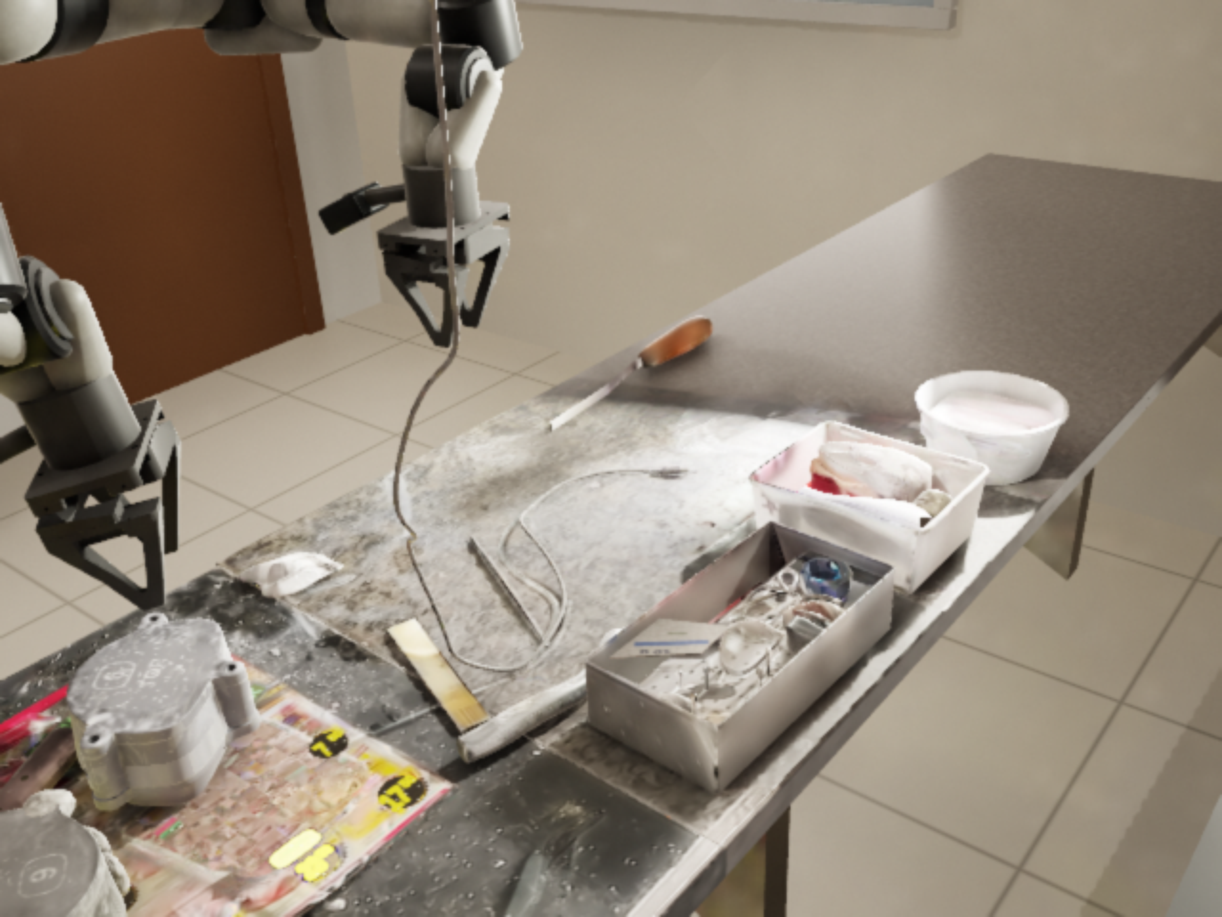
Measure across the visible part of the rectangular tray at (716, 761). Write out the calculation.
Actual span: about 11.6 cm
Edge pixels: (683, 584), (804, 710)
Span in the image = sqrt((804 - 683)^2 + (710 - 584)^2) = 175 px
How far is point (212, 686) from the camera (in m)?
0.708
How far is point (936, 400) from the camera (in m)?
1.053
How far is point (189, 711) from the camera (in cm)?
68.2
